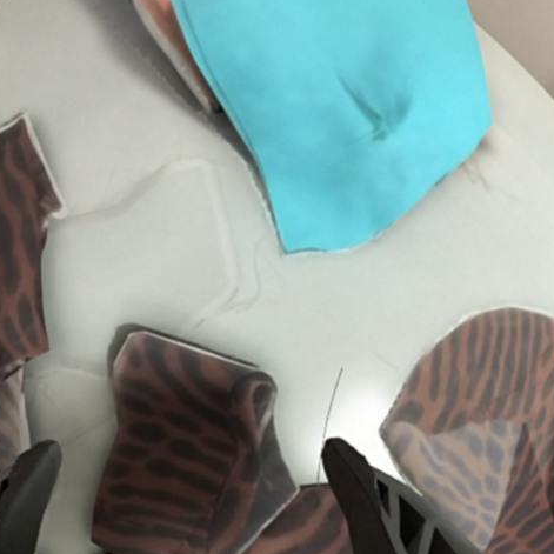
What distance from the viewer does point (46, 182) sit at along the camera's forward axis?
0.529 ft

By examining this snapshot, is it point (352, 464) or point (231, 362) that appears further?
point (231, 362)

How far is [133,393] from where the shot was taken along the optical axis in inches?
6.05

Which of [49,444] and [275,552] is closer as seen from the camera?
[49,444]

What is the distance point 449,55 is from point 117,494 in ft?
0.779

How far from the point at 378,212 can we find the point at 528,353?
108 millimetres

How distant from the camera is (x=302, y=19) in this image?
0.136m

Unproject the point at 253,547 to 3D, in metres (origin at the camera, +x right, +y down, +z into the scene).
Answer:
(-0.005, 0.109, 0.148)

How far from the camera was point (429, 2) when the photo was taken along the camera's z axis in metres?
0.156

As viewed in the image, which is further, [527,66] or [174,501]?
[527,66]

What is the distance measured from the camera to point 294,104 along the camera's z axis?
0.480 ft

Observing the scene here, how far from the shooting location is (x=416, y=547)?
0.265ft

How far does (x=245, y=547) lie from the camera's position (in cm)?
14.6

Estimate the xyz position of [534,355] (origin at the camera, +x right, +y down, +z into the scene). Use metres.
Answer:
(0.133, 0.041, 0.189)

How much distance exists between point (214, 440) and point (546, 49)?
1.391 ft

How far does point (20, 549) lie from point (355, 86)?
0.175 meters

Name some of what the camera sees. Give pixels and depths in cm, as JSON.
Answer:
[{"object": "short fabric offcut", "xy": [171, 488], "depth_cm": 15.1}]

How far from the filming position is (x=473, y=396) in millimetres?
179
